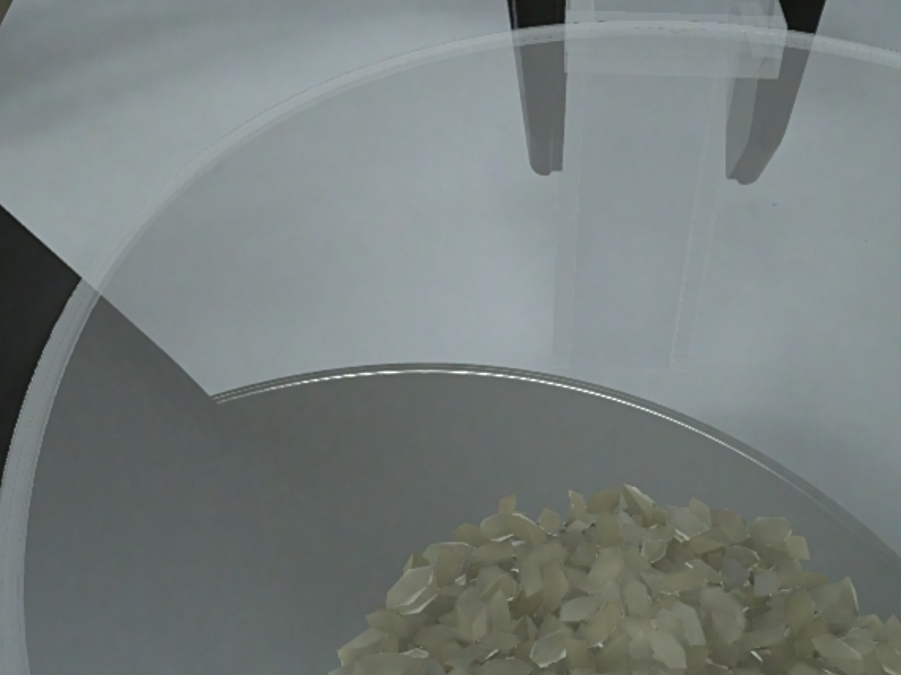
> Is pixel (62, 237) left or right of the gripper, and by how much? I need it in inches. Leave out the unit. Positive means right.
-8.0
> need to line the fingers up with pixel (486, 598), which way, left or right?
left
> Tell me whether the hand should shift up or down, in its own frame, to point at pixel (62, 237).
down
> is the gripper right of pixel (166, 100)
yes
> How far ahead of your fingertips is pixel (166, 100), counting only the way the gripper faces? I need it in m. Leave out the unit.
0.404
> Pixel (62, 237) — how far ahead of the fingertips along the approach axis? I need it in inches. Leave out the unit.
12.1
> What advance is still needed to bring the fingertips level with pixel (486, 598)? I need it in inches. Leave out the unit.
0.2
